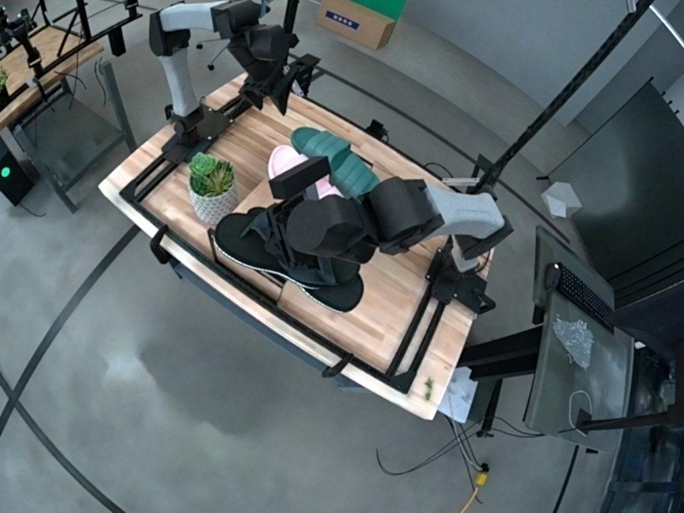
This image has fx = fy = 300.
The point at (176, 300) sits 142.7 cm from the camera.
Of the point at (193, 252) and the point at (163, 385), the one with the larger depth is the point at (163, 385).
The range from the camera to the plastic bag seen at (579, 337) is 71.6 cm.
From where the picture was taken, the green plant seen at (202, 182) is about 66.1 cm away.
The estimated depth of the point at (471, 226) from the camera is 42.7 cm.
